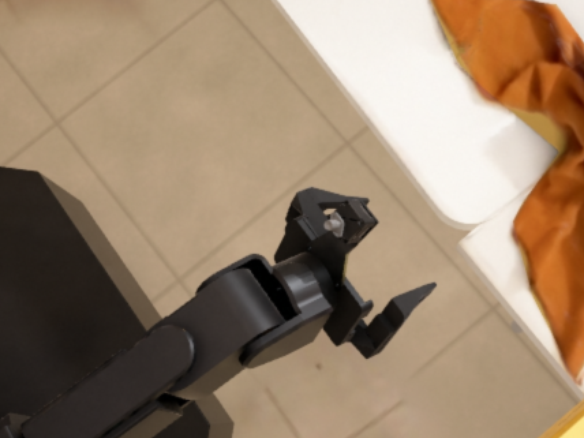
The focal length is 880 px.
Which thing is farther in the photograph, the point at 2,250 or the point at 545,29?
the point at 2,250

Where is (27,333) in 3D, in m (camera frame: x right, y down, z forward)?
(-0.399, 0.173, 1.341)

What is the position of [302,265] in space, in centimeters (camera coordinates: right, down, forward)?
(0.8, 3.8, 72.1)

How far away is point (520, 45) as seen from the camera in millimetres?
874

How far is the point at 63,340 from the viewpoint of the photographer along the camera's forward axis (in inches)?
52.49

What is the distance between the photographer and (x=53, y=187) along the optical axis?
1.430m

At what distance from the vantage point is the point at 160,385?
67.1cm

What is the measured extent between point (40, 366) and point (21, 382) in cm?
3.7

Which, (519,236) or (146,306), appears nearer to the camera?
(519,236)

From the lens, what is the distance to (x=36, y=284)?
4.451 ft

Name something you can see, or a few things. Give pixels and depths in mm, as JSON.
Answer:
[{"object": "orange cloth", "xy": [550, 73], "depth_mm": 863}]

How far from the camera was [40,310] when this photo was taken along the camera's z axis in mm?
1347

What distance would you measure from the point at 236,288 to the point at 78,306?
0.708m

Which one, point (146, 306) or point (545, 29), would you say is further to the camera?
point (146, 306)

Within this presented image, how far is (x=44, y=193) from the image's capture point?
4.553 ft

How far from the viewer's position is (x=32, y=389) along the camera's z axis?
132.2 centimetres

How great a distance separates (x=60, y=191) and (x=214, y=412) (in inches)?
17.43

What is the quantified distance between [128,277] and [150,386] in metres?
0.853
